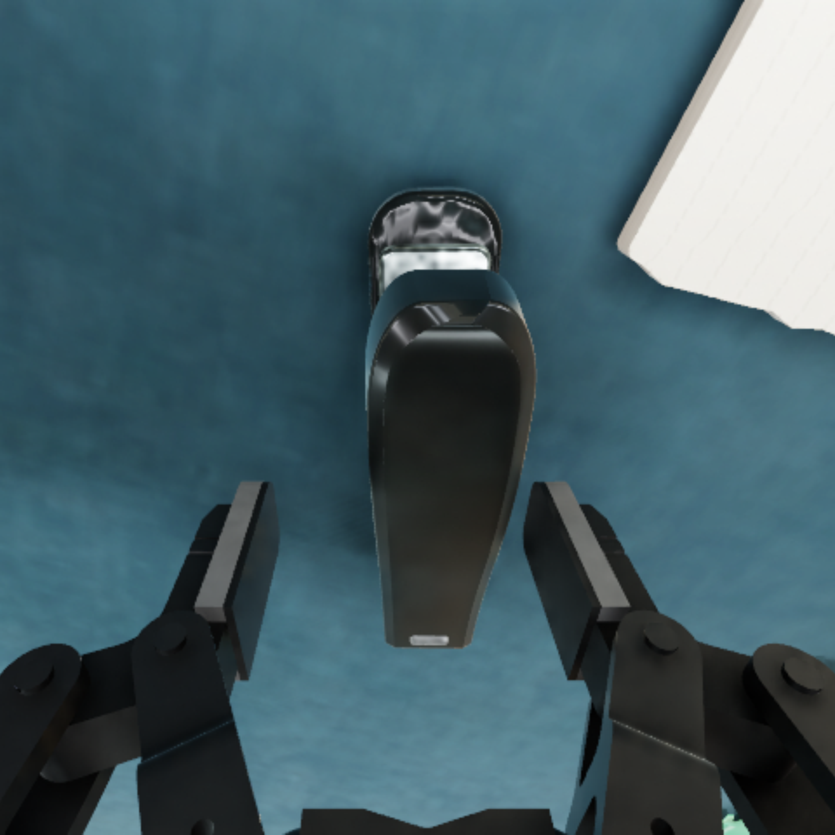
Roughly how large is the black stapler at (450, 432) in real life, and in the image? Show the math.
Actual span ≈ 12.1 cm
Endpoints: (450, 186), (450, 648)
Apparent span = 648 − 186 = 462 px
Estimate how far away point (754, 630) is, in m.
0.20
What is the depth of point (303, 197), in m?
0.12
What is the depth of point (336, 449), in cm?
15.9
